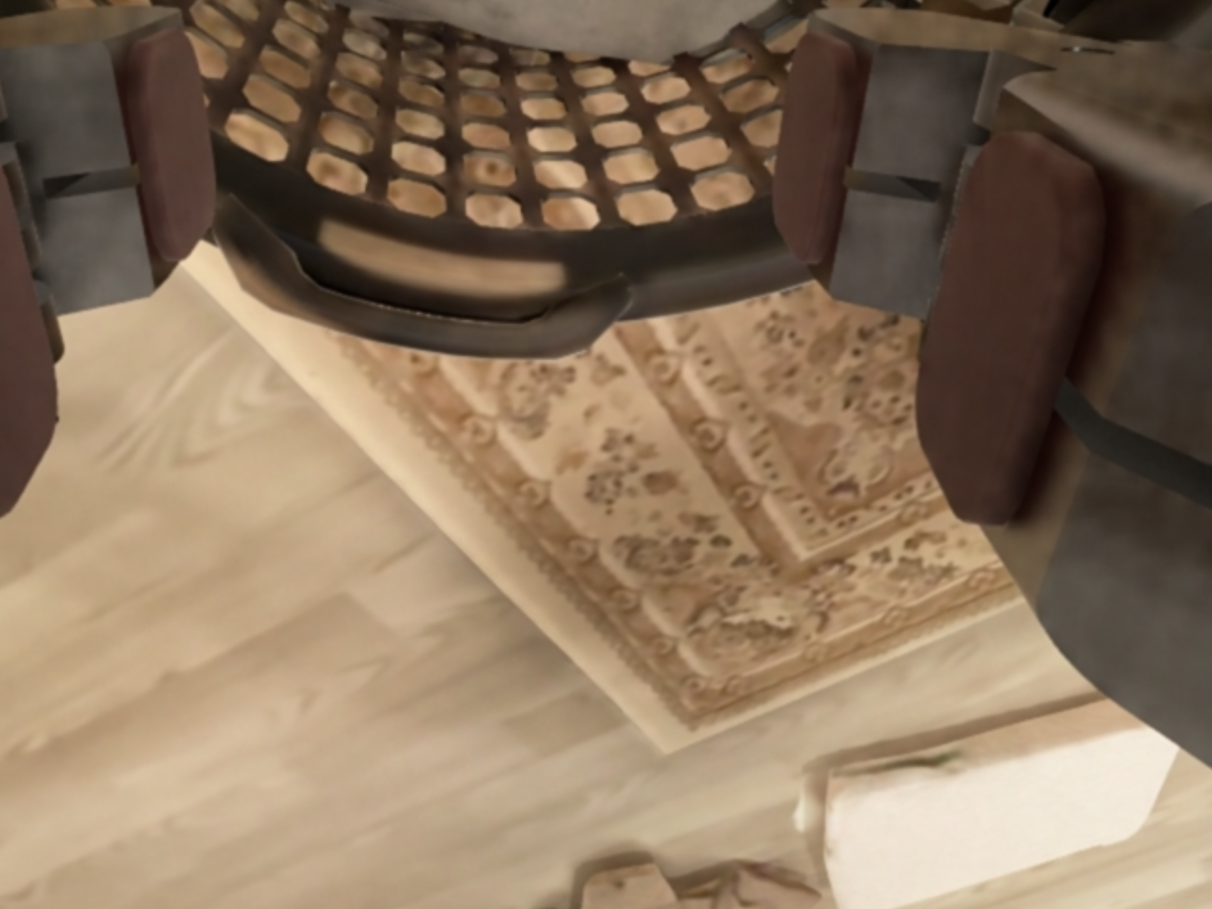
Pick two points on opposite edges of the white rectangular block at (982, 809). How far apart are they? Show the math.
True span ≈ 41.8 cm
Opposite edges: (823, 849), (1172, 762)
Span in the image = sqrt((1172 - 823)^2 + (849 - 762)^2) = 360 px
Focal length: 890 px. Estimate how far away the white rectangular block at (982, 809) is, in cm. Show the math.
Depth = focal length * true span / span in the image = 890 * 41.8 / 360 = 103.3 cm
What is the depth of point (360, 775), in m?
1.031
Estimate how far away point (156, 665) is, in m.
0.882
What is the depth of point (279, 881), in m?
1.159
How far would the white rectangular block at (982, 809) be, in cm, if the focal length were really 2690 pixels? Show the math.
Depth = focal length * true span / span in the image = 2690 * 41.8 / 360 = 312.3 cm
